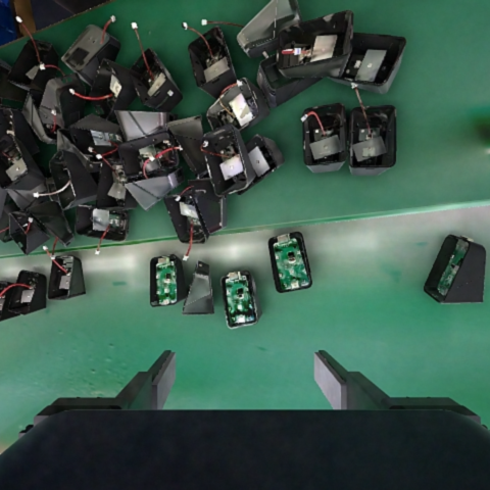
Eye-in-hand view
Considering the housing at pixel (206, 54) and the spot at (436, 140), the one nearest the gripper tips turns out to be the spot at (436, 140).
I need to move sideways to line up with the spot at (347, 263), and the move is 0.126 m to the right.
The forward distance from the fingertips along the tool axis to the spot at (347, 263) is 0.153 m.
Distance from the fingertips to the spot at (170, 403): 0.330 m.
Seen from the wrist camera, the spot at (347, 263) sits off the gripper axis vertically, at 0.059 m up.
